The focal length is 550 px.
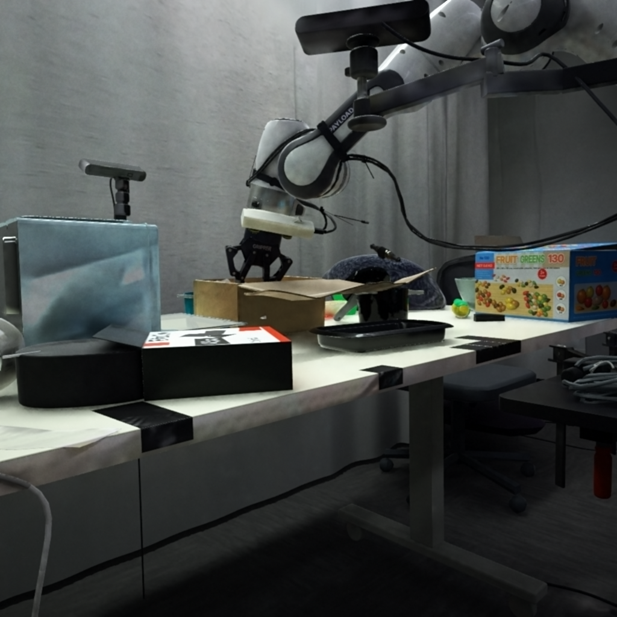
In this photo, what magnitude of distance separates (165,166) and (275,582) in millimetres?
1306

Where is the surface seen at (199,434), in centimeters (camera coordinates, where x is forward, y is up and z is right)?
(52.9, -12.1, -10.5)

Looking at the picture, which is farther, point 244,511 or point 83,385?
point 244,511

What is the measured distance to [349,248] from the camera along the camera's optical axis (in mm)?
2391

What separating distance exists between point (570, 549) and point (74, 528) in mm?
1514

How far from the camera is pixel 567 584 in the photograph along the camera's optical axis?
1.547m

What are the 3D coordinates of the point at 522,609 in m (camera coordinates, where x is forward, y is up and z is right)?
(1.390, -0.760, 0.541)

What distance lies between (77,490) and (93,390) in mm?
1220

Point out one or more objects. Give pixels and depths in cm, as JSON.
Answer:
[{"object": "black baking tray", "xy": [378, 335], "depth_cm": 86.2}]

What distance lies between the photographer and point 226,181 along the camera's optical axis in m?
1.917

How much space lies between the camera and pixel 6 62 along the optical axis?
1.433m

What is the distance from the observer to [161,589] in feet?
5.139

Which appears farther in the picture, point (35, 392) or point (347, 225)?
point (347, 225)

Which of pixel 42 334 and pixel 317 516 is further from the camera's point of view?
pixel 317 516

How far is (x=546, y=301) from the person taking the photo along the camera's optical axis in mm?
1260

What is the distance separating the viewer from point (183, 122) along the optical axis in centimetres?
178.9

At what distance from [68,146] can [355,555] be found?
1492 mm

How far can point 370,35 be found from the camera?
0.698 m
